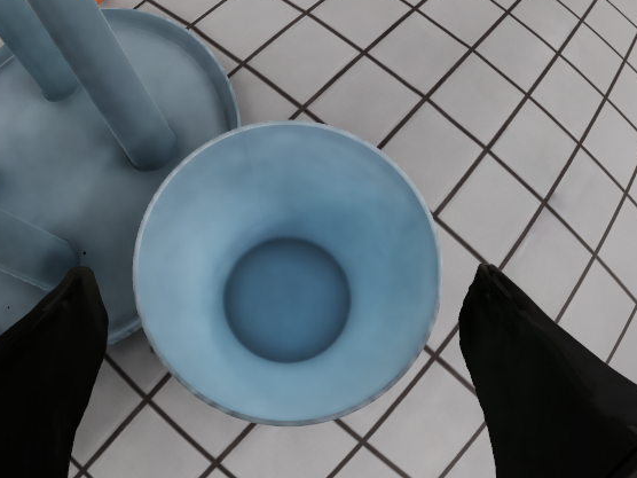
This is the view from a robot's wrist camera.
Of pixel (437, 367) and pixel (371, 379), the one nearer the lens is pixel (371, 379).
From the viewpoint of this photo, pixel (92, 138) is 192 millimetres away.
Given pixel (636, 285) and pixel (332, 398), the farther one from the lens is pixel (636, 285).
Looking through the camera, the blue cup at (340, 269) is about 184 millimetres away.
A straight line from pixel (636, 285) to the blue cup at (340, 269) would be 164 millimetres long.
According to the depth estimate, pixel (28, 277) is 150 millimetres from the camera.
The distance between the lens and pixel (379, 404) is 176 millimetres.
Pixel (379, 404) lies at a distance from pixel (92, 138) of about 179 millimetres.
